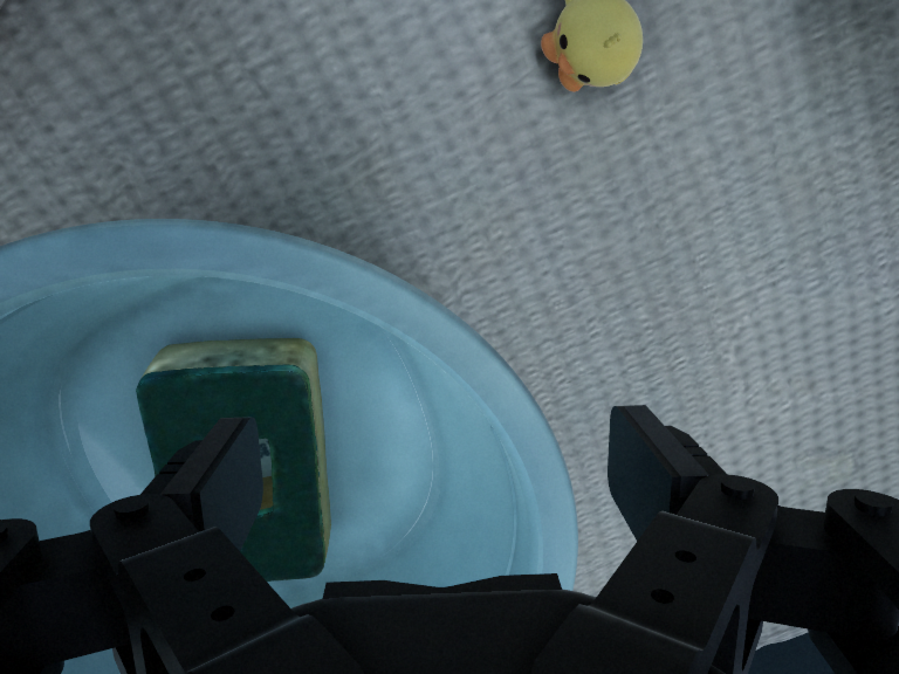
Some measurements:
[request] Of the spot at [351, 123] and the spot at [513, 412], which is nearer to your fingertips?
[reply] the spot at [513, 412]
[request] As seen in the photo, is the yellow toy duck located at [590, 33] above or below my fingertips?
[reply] above
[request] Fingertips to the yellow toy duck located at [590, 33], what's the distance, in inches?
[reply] 6.3 inches
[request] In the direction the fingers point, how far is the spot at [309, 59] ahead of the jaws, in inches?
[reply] 5.2 inches
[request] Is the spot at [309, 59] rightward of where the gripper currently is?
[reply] no
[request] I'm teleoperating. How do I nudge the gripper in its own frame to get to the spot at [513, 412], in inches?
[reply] right: 1.0 inches / down: 0.6 inches / forward: 2.2 inches
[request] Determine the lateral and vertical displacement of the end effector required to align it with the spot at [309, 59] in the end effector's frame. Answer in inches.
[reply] left: 1.8 inches / up: 4.0 inches
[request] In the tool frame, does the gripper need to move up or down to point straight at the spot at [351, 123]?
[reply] up
